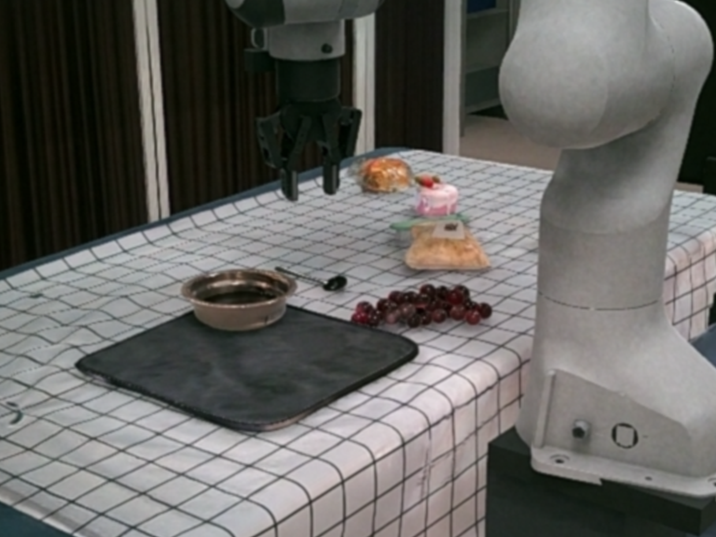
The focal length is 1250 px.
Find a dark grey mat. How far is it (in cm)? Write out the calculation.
Pixel: (261, 380)
Edges: (95, 378), (412, 360)
Apparent span = √((412 - 95)² + (378 - 360)²) = 318 px
Real span ≈ 33.2 cm
Depth = focal length · real span / apparent span = 1250 · 33.2 / 318 = 130.5 cm
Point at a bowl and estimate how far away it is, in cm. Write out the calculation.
Pixel: (220, 301)
Edges: (188, 299), (286, 299)
Apparent span = 286 - 188 = 98 px
Real span ≈ 11.1 cm
Depth = focal length · real span / apparent span = 1250 · 11.1 / 98 = 141.6 cm
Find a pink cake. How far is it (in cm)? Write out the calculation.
Pixel: (443, 202)
Edges: (414, 194), (457, 194)
Apparent span = 457 - 414 = 43 px
Real span ≈ 6.6 cm
Depth = focal length · real span / apparent span = 1250 · 6.6 / 43 = 191.9 cm
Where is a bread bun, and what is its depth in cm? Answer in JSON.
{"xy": [380, 182], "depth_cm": 198.6}
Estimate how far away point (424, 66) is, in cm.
285.8
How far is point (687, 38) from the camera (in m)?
1.028
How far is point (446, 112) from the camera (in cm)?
303.3
